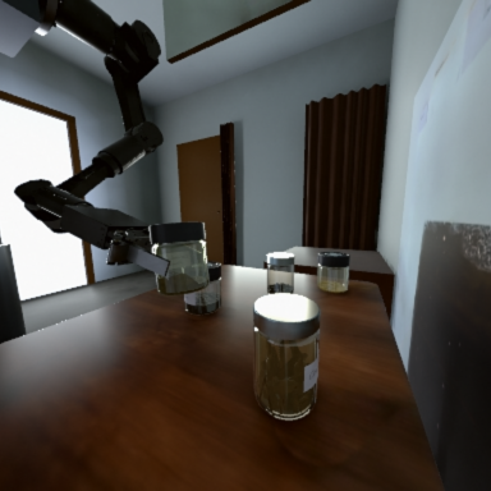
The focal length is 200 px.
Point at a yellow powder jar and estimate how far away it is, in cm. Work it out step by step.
Pixel: (335, 281)
Edges: (317, 278), (347, 279)
Span in the image = √((347 − 317)² + (279 − 278)²) = 30 px
Real span ≈ 8.2 cm
Distance from the camera = focal length × real span ÷ span in the image = 200 × 8.2 ÷ 30 = 54.7 cm
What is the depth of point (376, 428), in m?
0.202
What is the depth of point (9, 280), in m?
0.400
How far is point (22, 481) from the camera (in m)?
0.163
